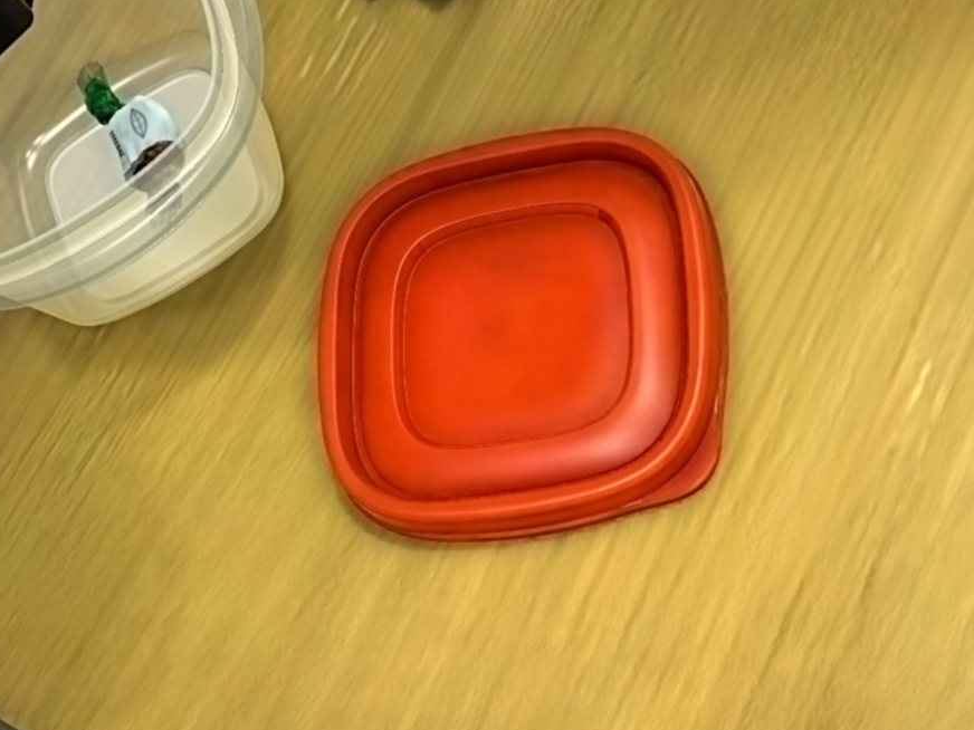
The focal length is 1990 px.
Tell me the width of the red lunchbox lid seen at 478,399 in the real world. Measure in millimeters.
114
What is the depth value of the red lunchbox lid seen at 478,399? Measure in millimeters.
536
